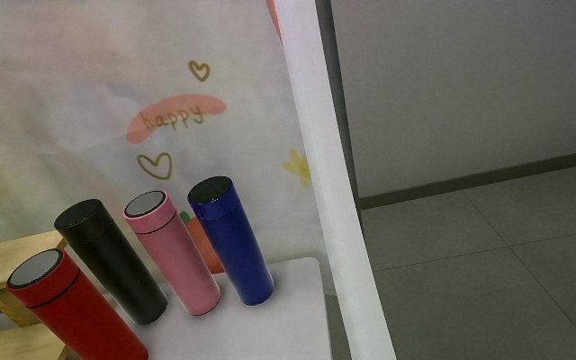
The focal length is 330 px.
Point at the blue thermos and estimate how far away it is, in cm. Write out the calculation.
Pixel: (235, 232)
Opposite edges: (220, 263), (259, 247)
Span in the image = sqrt((259 - 220)^2 + (263 - 247)^2) = 42 px
Physical span: about 6.2 cm
Distance = focal length * physical span / span in the image = 330 * 6.2 / 42 = 48.7 cm
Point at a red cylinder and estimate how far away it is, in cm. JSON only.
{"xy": [57, 274], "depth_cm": 37.0}
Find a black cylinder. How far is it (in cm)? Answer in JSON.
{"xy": [70, 221], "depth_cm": 43.8}
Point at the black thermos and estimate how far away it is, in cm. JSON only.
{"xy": [126, 284], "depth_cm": 50.1}
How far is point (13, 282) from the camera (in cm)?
36.4
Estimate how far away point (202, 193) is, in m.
0.433
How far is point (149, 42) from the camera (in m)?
0.427
